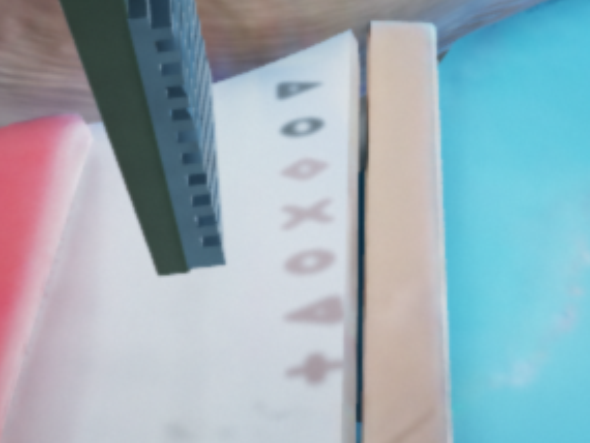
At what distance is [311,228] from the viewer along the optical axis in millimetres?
456

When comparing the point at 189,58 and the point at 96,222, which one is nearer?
the point at 189,58

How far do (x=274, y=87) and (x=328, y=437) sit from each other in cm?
7.1

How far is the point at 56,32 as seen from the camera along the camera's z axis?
47.2 centimetres

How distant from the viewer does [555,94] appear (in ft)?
1.628

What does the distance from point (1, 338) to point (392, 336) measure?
0.150 feet

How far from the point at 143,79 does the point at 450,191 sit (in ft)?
0.393

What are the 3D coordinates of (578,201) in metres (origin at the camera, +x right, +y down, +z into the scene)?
(0.036, -0.003, 0.477)

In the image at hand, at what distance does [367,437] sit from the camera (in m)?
0.422

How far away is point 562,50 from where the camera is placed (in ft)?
1.656

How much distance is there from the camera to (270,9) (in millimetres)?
485

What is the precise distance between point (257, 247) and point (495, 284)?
0.031m

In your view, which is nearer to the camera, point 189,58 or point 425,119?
point 189,58

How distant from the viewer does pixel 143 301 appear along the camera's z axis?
44.6 centimetres

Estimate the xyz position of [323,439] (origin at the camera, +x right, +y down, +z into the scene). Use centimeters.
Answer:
(0.3, 2.5, 42.3)

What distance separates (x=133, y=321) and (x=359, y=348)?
1.11 inches

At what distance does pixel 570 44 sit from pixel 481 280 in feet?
0.182

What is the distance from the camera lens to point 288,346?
437 mm

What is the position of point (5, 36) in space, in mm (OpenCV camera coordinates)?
(-36, -23, 470)

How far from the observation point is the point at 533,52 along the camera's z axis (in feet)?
1.654
